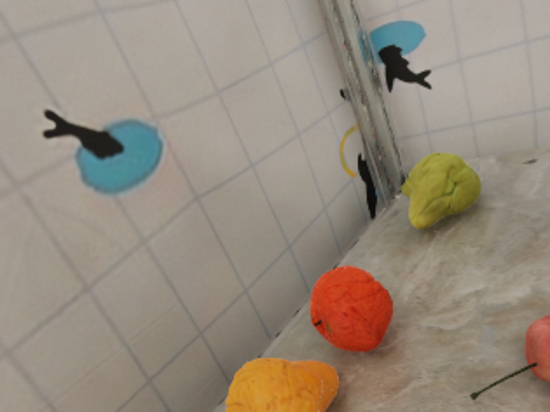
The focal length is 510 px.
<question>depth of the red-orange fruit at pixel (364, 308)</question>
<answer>358 mm</answer>
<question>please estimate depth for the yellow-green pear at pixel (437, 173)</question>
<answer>511 mm</answer>
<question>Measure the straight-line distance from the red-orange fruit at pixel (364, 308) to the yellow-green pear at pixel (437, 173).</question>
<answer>208 mm</answer>
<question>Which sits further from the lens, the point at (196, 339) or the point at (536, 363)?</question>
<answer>The point at (196, 339)</answer>
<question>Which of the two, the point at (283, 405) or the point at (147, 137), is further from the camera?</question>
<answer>The point at (147, 137)</answer>
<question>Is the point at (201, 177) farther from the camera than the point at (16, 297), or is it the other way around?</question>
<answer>The point at (201, 177)</answer>
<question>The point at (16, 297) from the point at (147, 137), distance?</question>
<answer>169 mm</answer>
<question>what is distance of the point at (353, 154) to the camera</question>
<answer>696 mm</answer>
